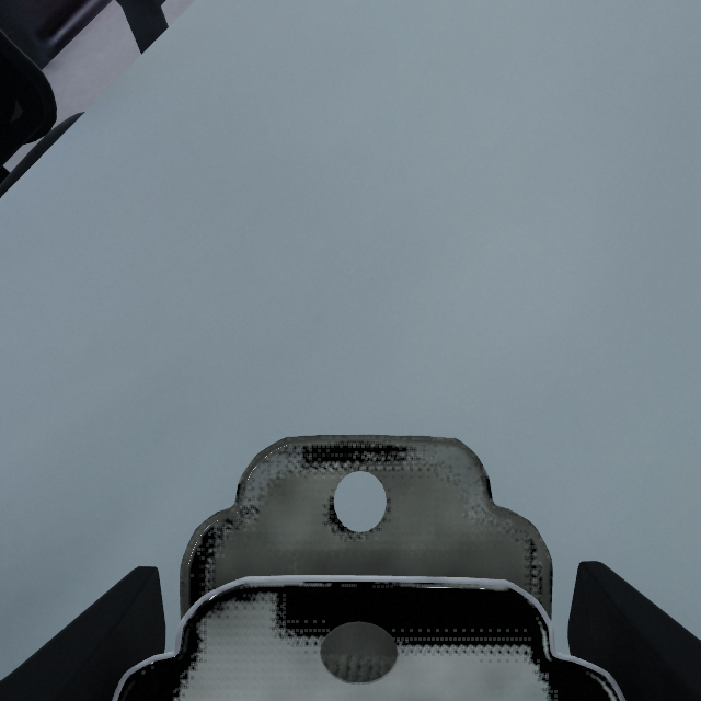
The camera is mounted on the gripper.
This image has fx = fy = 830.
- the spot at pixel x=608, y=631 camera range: 10 cm.
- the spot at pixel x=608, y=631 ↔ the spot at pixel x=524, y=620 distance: 2 cm.
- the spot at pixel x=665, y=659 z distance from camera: 8 cm.
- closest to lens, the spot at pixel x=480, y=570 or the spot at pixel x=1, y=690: The spot at pixel x=1, y=690.
